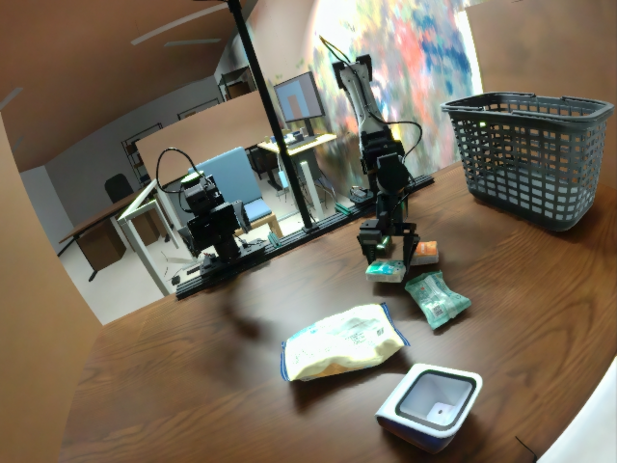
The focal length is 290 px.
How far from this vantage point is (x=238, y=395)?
427 mm

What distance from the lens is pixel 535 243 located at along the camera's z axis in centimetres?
49.7

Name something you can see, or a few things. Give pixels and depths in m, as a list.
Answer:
- grey plastic basket (554,206): 0.455 m
- white barcode scanner (424,405): 0.286 m

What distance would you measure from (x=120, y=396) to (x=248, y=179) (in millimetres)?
1777

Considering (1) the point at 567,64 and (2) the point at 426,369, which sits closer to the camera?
(2) the point at 426,369

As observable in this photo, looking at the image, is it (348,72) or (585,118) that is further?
(348,72)

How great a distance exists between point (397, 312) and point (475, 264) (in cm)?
20.0

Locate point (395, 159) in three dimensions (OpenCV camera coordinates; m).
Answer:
(0.153, -0.126, 0.478)

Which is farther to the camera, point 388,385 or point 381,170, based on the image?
point 381,170

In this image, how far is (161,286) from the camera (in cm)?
143.1

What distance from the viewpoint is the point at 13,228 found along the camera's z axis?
462 millimetres

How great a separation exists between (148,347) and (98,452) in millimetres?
302

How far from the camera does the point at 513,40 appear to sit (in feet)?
2.171

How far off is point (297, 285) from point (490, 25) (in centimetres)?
113.1

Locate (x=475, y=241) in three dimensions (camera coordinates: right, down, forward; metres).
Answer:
(0.384, 0.023, 0.583)

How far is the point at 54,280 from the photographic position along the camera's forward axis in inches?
23.11

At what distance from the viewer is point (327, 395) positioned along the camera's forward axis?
15.26 inches

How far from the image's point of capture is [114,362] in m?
0.574
